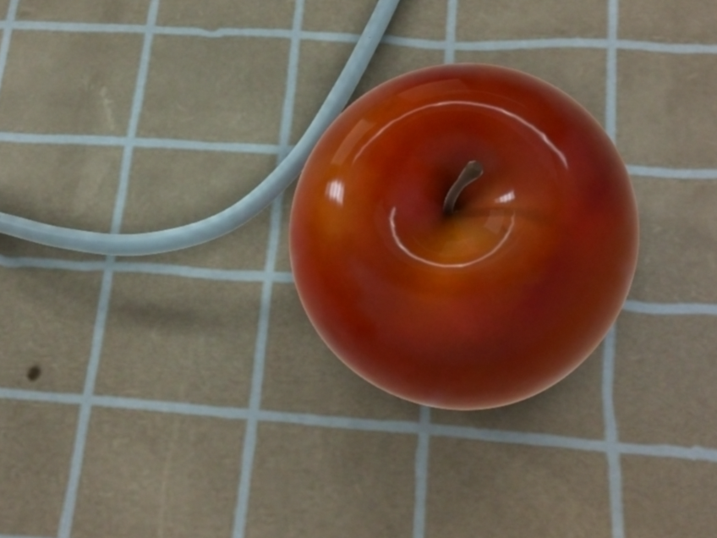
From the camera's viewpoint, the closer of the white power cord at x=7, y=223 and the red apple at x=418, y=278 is the red apple.
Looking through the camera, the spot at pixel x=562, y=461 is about 21.5 cm away.
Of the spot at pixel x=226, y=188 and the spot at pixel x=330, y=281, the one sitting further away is the spot at pixel x=226, y=188.
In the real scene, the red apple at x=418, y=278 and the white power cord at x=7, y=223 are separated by 13.2 cm, point to point.
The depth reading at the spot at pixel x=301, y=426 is 22.1 cm.
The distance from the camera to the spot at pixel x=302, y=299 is 18.2 cm.
